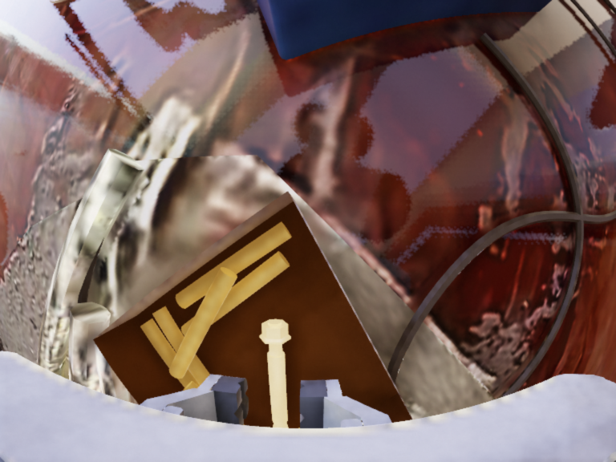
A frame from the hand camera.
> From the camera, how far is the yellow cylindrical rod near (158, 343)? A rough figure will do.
Roughly 11 centimetres.
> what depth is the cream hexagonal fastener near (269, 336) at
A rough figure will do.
That's 11 centimetres.
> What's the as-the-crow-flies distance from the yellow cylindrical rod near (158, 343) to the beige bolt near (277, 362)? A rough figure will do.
Somewhere around 6 centimetres.
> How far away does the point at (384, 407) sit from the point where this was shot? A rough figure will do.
12 centimetres, roughly.
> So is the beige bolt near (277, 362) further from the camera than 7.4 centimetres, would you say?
Yes.
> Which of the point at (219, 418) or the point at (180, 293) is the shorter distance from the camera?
Pretty sure it's the point at (219, 418).
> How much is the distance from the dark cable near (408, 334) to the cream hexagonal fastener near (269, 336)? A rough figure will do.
About 7 centimetres, straight-line.
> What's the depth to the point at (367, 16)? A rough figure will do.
Roughly 11 centimetres from the viewpoint.
